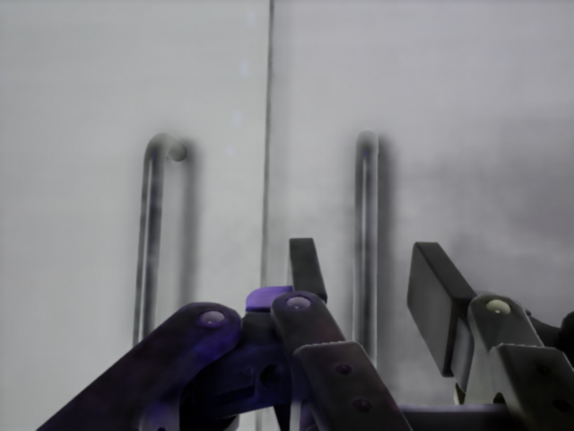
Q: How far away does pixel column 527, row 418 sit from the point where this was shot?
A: I'd estimate 8.7 cm.
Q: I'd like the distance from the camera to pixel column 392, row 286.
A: I'd estimate 22.4 cm.
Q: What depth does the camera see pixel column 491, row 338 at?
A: I'd estimate 11.4 cm.
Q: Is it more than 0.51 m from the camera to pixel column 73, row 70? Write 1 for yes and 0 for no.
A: 0
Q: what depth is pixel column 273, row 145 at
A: 24.0 cm from the camera.
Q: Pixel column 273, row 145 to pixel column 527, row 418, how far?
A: ~16.9 cm
